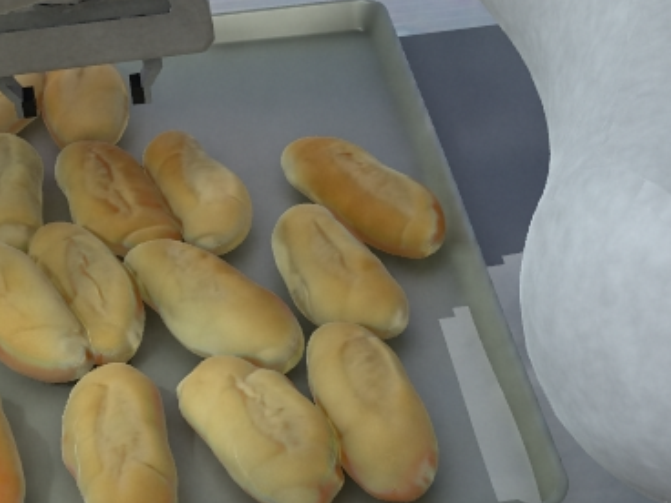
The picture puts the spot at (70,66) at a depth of 4.0 feet.
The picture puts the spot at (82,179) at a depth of 3.9 feet.
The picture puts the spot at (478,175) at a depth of 4.0 feet.
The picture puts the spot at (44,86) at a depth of 4.4 feet.
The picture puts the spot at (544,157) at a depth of 4.0 feet.
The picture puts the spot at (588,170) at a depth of 1.4 feet.
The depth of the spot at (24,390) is 3.3 feet.
